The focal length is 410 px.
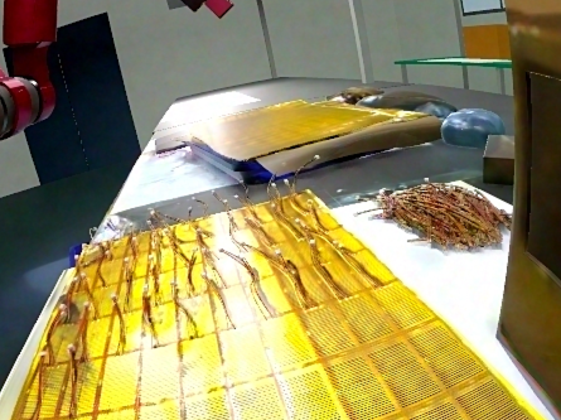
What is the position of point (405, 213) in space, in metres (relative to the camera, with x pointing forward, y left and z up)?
(0.331, -0.105, -0.002)

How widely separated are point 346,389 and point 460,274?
0.125 meters

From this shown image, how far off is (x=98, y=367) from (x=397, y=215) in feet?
0.860

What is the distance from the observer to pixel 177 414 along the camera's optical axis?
6.90 inches

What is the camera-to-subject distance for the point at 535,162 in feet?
0.515

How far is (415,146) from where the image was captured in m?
0.576

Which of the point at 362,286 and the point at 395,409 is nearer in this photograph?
the point at 395,409

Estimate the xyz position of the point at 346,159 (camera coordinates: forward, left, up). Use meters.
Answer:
(0.548, -0.090, 0.069)

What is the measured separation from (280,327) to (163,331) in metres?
0.076

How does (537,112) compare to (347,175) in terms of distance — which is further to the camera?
(347,175)

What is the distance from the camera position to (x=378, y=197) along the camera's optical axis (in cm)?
38.9

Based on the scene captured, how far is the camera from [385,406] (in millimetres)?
164

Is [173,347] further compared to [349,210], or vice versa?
[349,210]

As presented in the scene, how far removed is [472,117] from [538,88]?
431 millimetres

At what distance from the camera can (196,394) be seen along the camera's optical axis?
7.39 inches

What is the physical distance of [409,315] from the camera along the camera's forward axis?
221 mm

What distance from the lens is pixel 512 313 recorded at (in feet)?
0.567
